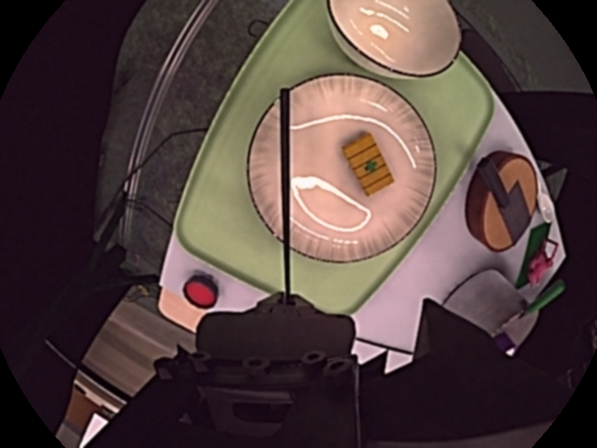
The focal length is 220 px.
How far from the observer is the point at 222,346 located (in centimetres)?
7.0

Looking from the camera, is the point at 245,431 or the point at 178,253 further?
the point at 178,253

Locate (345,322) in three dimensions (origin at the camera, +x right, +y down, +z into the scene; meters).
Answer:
(0.021, 0.044, 0.091)

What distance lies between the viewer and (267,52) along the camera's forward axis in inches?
6.71

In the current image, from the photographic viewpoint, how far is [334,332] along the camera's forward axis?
8.2cm

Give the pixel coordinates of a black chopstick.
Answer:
(286,207)

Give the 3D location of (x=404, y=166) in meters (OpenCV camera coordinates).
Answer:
(0.109, -0.059, 0.207)

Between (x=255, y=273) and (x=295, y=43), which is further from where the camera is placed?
(x=255, y=273)

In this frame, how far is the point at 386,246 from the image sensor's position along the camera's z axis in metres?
0.22

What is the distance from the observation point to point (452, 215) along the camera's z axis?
9.56 inches

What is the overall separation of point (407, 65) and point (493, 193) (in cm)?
17.0

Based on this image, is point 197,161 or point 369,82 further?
point 197,161

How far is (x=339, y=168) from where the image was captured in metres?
0.21

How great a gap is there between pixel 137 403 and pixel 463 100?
1.066ft

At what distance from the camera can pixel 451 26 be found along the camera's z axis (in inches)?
4.15

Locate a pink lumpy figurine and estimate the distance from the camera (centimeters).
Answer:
(537,261), 24.6 centimeters

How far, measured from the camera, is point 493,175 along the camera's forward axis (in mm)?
169

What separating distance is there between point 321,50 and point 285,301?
0.798ft

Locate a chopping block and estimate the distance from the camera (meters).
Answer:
[492,232], 0.213 meters

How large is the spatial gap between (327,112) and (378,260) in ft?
0.60

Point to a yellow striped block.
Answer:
(371, 179)
